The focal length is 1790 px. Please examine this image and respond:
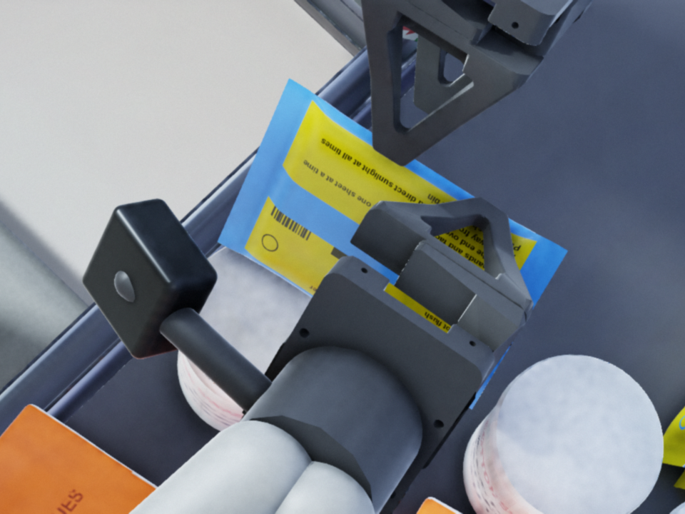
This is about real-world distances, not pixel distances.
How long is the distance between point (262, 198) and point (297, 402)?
0.516ft

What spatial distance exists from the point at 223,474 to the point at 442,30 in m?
0.171

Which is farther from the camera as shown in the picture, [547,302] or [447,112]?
[547,302]

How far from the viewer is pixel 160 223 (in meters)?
0.638

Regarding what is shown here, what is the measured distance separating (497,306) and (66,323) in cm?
107.3

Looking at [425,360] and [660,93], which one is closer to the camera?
[425,360]

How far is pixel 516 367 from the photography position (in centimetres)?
85.5

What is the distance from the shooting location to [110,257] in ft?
2.108

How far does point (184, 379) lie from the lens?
2.629 ft

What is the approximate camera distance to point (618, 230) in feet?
2.900

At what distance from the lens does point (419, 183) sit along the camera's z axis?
2.280 ft

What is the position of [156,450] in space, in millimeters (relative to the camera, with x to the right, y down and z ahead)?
(-85, 88, 818)

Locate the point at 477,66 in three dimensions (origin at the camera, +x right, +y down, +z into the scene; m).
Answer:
(0.047, -0.066, 0.623)

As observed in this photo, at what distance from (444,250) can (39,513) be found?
0.234m

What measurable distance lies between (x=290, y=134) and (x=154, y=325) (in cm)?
12.0

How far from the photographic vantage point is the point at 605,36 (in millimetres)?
916

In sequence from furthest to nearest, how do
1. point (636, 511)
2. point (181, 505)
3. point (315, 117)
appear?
point (636, 511) > point (315, 117) > point (181, 505)

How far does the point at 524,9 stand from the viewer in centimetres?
59.5

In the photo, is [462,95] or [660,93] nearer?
[462,95]

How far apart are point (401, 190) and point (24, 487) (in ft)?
0.685

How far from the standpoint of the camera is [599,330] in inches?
34.12

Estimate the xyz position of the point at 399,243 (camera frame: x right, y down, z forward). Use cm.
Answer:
(2.0, -0.5, 63.2)

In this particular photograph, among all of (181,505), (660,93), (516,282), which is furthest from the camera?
(660,93)
